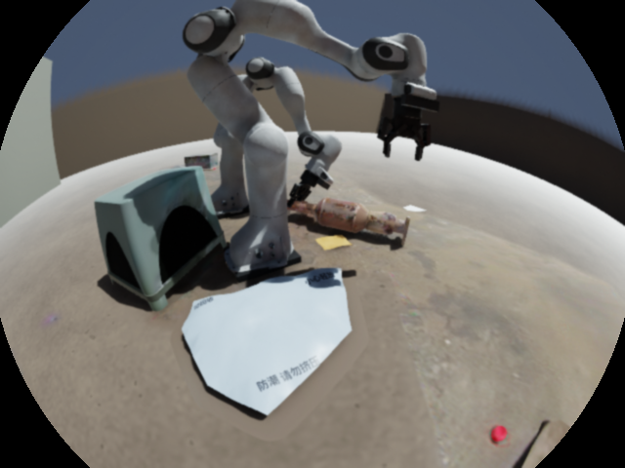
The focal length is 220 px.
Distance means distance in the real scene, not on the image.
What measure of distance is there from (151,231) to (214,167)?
1.71m

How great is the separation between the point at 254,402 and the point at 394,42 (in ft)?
2.49

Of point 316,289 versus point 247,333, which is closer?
point 247,333

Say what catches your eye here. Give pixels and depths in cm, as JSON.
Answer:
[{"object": "green plastic stool", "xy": [176, 213], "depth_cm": 52.3}, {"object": "white flat panel", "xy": [250, 336], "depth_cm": 39.3}, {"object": "rusty brown pipe", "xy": [322, 212], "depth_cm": 83.1}]

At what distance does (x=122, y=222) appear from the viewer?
14.77 inches

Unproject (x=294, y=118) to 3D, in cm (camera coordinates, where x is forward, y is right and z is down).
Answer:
(89.4, -8.0, -51.3)

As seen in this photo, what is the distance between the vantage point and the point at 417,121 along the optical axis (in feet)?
1.55

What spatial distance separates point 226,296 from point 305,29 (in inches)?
25.25

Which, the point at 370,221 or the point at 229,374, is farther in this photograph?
the point at 370,221

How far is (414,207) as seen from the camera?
1.13 meters

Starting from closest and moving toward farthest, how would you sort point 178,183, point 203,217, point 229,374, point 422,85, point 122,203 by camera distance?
point 229,374
point 122,203
point 422,85
point 178,183
point 203,217

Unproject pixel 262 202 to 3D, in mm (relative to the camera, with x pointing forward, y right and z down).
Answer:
(569, -131, -83)

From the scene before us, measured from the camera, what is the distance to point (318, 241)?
2.597 feet

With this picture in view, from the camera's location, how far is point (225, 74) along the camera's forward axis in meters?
0.40

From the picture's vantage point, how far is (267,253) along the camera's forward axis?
0.63 m

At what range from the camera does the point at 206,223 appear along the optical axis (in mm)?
650

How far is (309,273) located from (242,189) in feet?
2.00

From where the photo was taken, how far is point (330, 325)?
0.43 m
